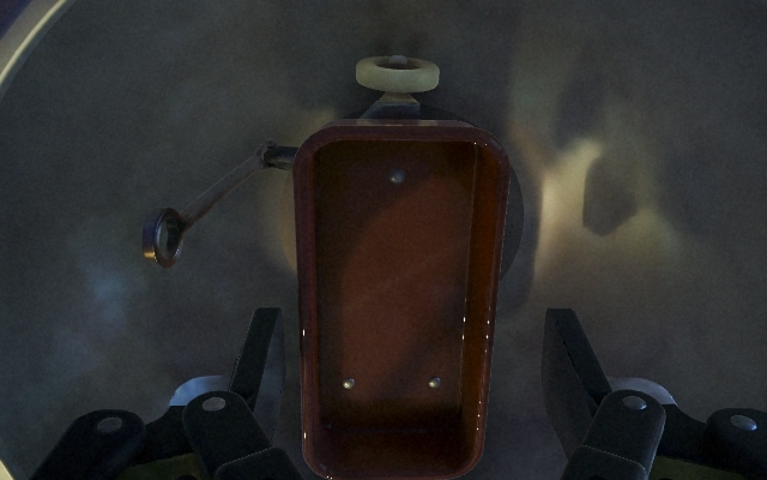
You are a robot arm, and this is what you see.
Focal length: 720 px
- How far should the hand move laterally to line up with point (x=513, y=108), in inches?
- 1 in right.
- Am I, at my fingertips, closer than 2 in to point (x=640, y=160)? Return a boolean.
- False
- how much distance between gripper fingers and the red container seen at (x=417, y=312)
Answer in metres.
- 0.01 m.
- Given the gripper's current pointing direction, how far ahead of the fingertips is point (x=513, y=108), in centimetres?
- 3 cm.
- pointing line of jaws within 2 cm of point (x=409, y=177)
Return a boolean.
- False
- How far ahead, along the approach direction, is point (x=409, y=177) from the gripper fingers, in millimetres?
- 7 mm.
